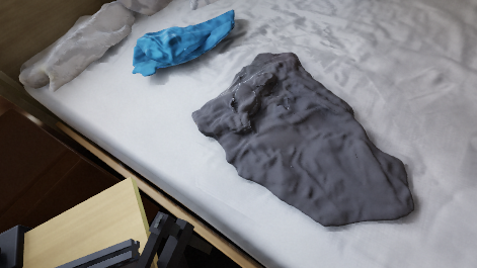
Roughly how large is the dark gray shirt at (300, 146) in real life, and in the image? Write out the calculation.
Real size ≈ 42.4 cm
Edges: (235, 76), (369, 221)
Size in the image = √((369 - 235)² + (221 - 76)²) = 197 px
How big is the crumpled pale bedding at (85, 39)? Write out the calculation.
Real size ≈ 39.0 cm
Edges: (29, 86), (126, 7)
Size in the image = √((126 - 29)² + (86 - 7)²) = 125 px
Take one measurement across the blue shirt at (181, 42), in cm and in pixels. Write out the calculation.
Real size ≈ 30.8 cm
Edges: (132, 59), (234, 25)
Size in the image = √((234 - 132)² + (59 - 25)²) = 108 px
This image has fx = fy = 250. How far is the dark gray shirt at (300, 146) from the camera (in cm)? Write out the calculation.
Distance = focal length × real size / size in the image = 250 × 42.4 / 197 = 53.8 cm
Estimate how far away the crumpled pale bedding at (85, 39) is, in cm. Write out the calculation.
Distance = focal length × real size / size in the image = 250 × 39.0 / 125 = 78.0 cm
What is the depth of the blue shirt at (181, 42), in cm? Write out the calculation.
Distance = focal length × real size / size in the image = 250 × 30.8 / 108 = 71.3 cm
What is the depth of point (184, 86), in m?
0.684
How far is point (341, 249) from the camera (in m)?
0.415
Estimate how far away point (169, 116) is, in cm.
63.0
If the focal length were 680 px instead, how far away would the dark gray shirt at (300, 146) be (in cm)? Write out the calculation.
Distance = focal length × real size / size in the image = 680 × 42.4 / 197 = 146.4 cm
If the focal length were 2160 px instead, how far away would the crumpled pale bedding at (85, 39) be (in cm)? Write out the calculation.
Distance = focal length × real size / size in the image = 2160 × 39.0 / 125 = 673.9 cm
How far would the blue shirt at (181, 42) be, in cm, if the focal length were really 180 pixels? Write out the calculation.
Distance = focal length × real size / size in the image = 180 × 30.8 / 108 = 51.3 cm
